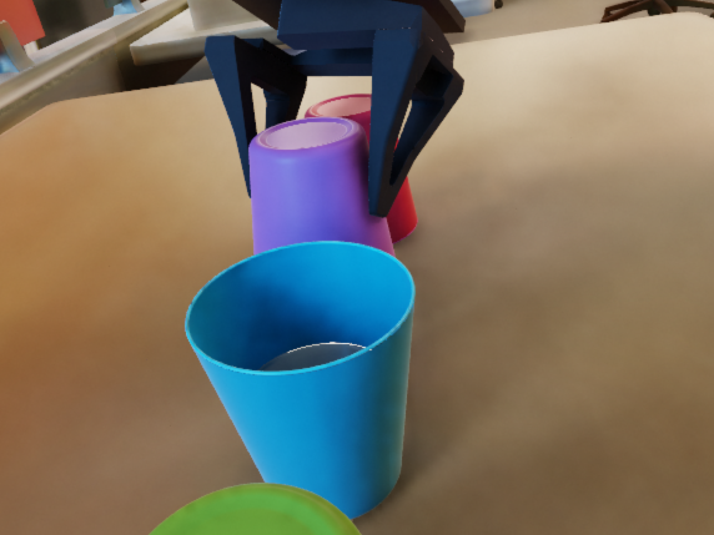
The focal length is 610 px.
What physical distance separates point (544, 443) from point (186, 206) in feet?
1.18

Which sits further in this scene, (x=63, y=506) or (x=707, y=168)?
(x=707, y=168)

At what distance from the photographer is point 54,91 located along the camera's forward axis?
3.305ft

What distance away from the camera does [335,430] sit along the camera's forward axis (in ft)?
0.63

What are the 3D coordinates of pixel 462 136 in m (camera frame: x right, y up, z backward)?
(0.094, 0.118, -0.562)

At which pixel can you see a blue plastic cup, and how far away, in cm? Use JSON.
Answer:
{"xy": [321, 424], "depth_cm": 18.8}

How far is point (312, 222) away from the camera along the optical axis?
0.27m

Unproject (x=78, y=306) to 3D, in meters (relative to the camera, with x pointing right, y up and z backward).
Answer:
(-0.182, -0.025, -0.389)

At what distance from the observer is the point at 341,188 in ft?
0.89

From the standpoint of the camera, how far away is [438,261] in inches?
15.02

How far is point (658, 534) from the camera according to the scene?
212mm

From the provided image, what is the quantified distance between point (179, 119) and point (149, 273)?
38.8cm

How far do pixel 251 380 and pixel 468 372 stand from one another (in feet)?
0.47

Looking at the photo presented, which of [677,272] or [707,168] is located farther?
[707,168]

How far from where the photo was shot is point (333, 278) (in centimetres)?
24.5

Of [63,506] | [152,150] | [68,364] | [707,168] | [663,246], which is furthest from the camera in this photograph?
[152,150]

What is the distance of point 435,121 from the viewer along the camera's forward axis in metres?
0.30

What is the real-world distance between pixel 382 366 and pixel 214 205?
349mm
